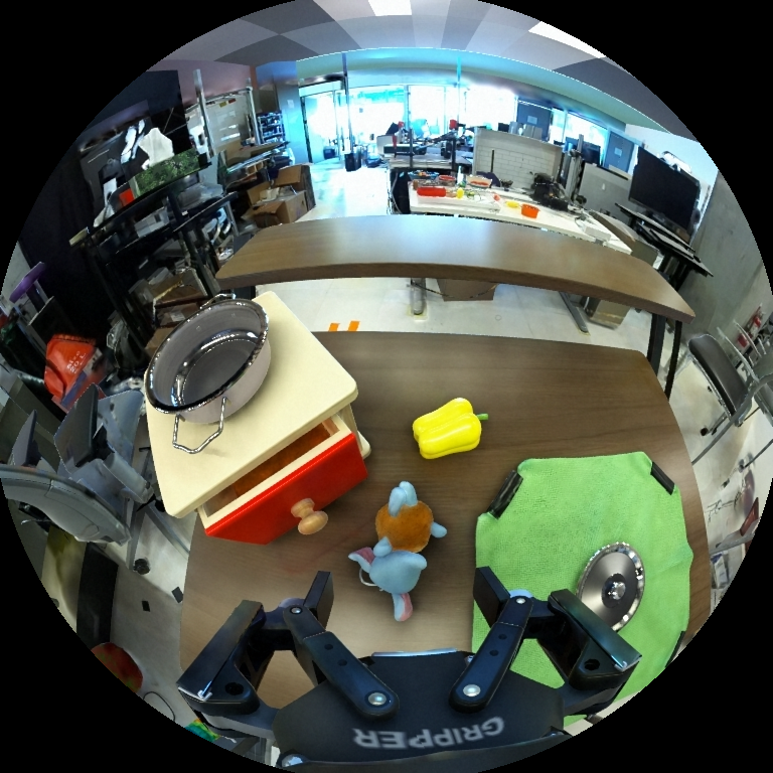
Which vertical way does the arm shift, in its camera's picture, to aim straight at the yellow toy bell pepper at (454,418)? up
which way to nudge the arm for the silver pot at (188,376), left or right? left
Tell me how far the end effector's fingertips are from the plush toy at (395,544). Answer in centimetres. approx. 4.5 centimeters
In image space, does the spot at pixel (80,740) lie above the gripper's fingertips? no
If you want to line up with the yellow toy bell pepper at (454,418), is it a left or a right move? right
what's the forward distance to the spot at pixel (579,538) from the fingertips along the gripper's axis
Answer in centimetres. approx. 5.0 centimeters
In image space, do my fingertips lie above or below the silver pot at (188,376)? below
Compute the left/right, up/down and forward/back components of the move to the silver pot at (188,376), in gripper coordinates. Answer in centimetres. left by 16.4 centimeters, up by 12.6 centimeters, forward by 2.1 centimeters
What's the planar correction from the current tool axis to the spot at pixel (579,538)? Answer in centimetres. right by 16.9 centimeters, down by 2.1 centimeters
